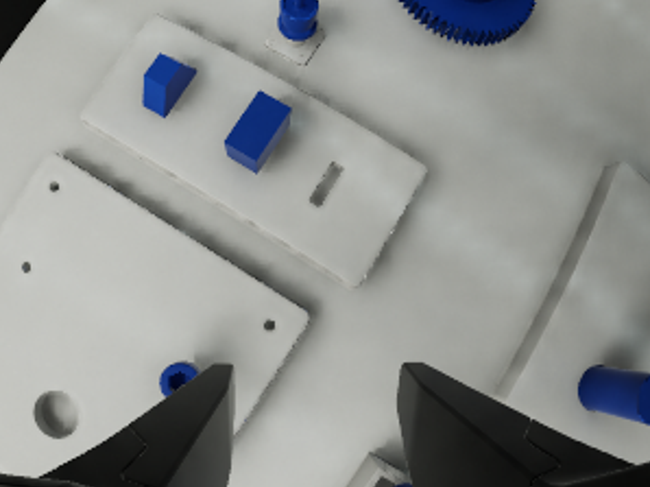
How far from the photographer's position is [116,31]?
0.648ft

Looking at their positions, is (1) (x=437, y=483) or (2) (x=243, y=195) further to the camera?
(2) (x=243, y=195)

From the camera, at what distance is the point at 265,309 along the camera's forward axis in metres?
0.181

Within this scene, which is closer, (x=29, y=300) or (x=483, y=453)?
(x=483, y=453)

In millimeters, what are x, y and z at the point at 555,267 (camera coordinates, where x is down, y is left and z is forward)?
(8, -89, 203)

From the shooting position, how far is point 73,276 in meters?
0.176

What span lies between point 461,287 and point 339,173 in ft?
0.195

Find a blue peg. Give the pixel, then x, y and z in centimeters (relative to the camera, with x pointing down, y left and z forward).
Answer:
(609, 396), at (4.8, -9.5, 16.4)

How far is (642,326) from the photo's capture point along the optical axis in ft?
0.622

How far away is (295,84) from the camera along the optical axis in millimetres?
201

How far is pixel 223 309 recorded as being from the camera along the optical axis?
0.180 metres

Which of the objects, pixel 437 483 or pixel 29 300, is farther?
pixel 29 300

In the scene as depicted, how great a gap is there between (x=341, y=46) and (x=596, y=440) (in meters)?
0.175

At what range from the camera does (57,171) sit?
180 millimetres

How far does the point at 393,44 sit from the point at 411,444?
0.159 m

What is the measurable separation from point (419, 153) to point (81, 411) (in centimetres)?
15.1

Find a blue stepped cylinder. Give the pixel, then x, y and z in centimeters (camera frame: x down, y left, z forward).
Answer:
(297, 16), at (-7.7, 0.7, 17.9)

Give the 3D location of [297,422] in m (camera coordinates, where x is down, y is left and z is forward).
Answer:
(0.061, 0.009, 0.186)

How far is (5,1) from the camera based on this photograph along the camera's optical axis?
0.661 feet

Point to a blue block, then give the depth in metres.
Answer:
(160, 99), 0.177 metres
